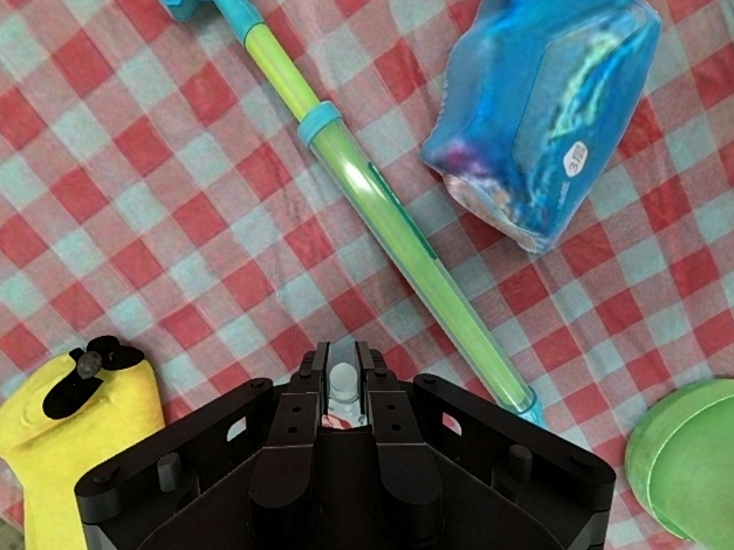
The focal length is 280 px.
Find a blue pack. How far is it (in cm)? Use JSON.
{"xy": [580, 70], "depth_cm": 14.8}
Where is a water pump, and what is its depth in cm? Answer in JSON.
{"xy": [412, 255], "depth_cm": 18.4}
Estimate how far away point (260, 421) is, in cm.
10.4
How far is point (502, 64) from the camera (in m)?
0.152
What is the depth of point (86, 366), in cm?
18.6
